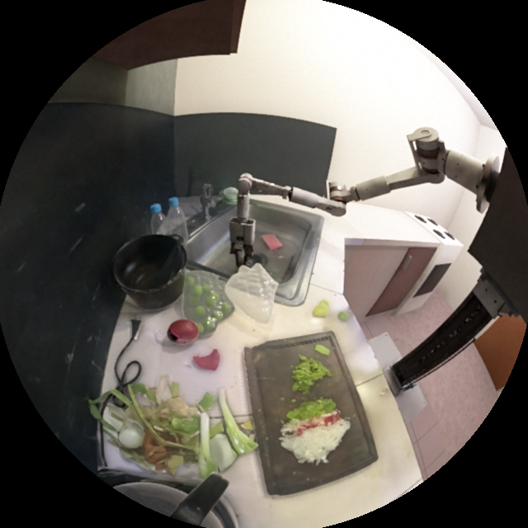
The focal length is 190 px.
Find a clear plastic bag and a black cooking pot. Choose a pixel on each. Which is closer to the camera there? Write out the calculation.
Clear plastic bag: pixel (257, 300), depth: about 40.3 cm
Black cooking pot: pixel (162, 268), depth: about 51.7 cm
Comparison: 40.3 < 51.7
Answer: clear plastic bag
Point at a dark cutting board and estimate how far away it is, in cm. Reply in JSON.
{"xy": [281, 358], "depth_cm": 33.9}
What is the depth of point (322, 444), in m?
0.191
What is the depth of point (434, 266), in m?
1.094
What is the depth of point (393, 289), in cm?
119.5
